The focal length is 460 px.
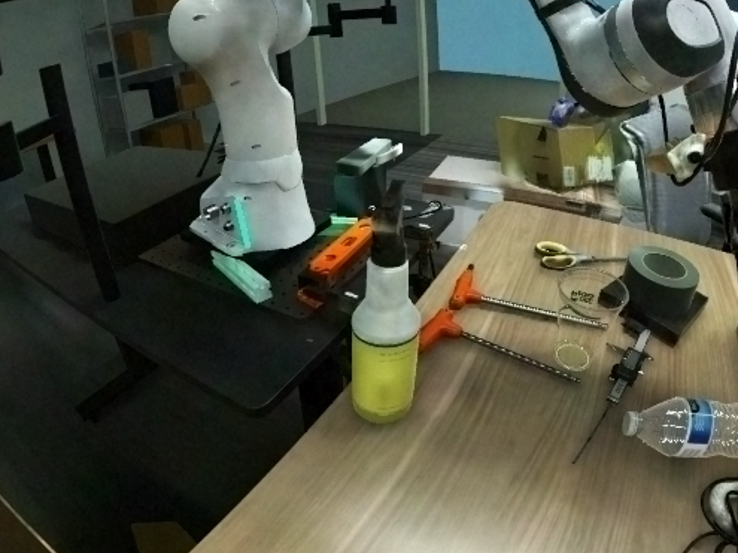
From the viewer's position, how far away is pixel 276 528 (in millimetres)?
377

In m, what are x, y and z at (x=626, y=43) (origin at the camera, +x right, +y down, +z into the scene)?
(0.236, -0.197, 0.326)

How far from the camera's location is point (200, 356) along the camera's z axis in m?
0.541

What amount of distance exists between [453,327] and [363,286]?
151mm

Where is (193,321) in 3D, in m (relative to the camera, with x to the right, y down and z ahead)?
(-0.245, 0.064, 0.605)

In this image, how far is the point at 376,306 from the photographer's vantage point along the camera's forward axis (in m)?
0.425

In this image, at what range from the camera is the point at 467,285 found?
2.259ft

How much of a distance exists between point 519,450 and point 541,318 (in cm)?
24.7

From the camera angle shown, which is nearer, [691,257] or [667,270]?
[667,270]

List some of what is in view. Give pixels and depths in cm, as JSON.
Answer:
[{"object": "water bottle", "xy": [692, 418], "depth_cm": 38.7}, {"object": "digital caliper", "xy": [619, 376], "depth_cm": 52.2}, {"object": "clear plastic cup", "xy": [583, 298], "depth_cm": 56.4}, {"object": "yellow label spray bottle", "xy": [383, 312], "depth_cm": 42.4}, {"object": "black square block", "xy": [643, 318], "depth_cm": 60.1}]

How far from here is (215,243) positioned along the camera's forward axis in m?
0.689

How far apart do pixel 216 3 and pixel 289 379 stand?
45.3 centimetres

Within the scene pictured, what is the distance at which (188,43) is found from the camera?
1.527ft

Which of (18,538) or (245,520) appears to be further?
(18,538)

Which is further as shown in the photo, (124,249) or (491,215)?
(491,215)

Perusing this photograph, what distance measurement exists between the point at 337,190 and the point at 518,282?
0.348m

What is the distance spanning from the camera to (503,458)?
1.460 ft

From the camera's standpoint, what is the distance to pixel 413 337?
0.438 m
